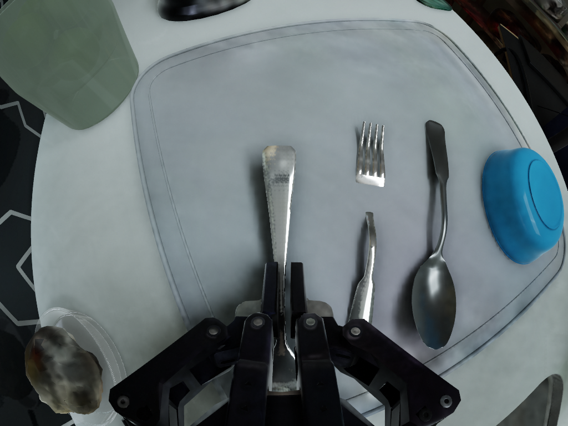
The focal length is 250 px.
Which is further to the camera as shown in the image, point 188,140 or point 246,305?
point 188,140

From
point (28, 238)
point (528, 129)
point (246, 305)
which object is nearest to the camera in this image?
point (246, 305)

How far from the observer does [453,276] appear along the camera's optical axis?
15.7 centimetres

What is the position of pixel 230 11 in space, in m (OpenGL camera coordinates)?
(-0.065, 0.246, -0.231)

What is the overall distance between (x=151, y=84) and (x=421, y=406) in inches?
11.67

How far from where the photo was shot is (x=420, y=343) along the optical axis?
0.146 m

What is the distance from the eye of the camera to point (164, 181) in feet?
0.570

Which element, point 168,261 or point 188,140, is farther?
point 188,140

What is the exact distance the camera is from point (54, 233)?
6.51 inches

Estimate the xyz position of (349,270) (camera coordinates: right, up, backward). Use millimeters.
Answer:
(44, -38, -159)

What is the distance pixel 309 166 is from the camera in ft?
0.579

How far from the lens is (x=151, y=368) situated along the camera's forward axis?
0.072 meters

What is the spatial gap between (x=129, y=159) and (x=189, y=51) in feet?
0.426

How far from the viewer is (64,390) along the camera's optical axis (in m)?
0.091

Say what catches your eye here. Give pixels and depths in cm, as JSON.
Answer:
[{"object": "blue bowl", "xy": [520, 186], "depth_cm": 13.7}, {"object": "lumpy grey-brown mass", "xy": [69, 379], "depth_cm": 9.5}, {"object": "silver spoon", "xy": [438, 290], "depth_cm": 15.2}, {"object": "fork", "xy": [361, 297], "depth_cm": 14.9}]

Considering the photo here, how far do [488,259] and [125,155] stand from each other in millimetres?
324

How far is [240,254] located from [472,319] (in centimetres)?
19.0

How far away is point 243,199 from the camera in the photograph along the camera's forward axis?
0.171 meters
